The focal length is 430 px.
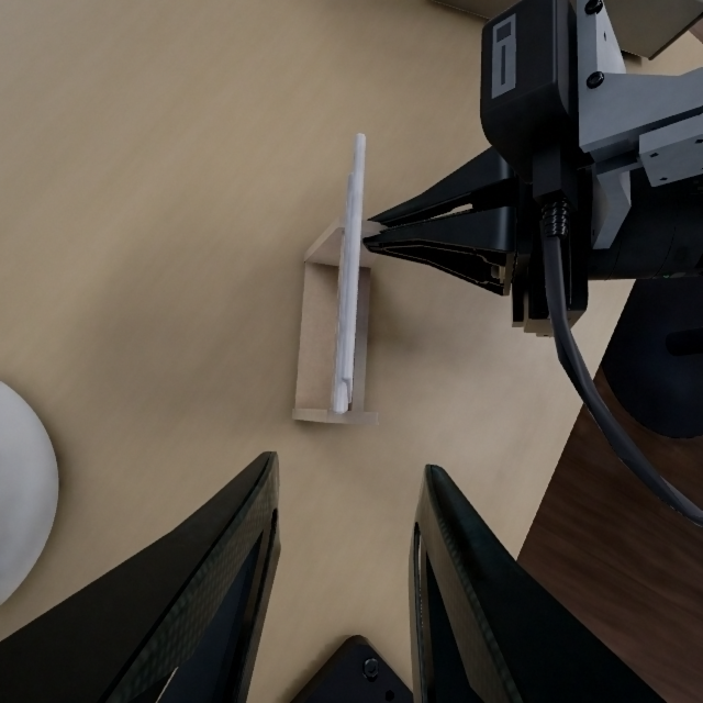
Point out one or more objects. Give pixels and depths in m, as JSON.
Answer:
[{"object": "white paper card", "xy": [346, 355], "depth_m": 0.125}]

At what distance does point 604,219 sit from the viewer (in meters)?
0.154

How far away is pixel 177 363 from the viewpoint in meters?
0.246

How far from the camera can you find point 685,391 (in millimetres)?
1304

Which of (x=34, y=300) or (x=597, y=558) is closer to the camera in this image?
(x=34, y=300)

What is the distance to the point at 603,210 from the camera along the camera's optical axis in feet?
0.510

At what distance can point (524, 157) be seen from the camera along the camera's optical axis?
140mm

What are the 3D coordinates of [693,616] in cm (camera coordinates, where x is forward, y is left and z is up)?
(120.8, -96.7, -75.0)

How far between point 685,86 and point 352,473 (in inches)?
8.94

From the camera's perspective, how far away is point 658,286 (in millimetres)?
1330

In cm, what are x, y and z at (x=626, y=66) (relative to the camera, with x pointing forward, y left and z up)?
(37.1, -23.9, 24.7)

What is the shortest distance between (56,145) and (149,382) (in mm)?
146

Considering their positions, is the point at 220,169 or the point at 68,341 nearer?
the point at 68,341

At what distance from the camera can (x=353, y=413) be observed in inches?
8.14

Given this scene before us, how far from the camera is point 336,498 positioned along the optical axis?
25.9cm

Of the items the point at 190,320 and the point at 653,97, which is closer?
the point at 653,97

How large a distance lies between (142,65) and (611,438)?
31.9cm

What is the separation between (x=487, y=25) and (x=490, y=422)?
8.85 inches
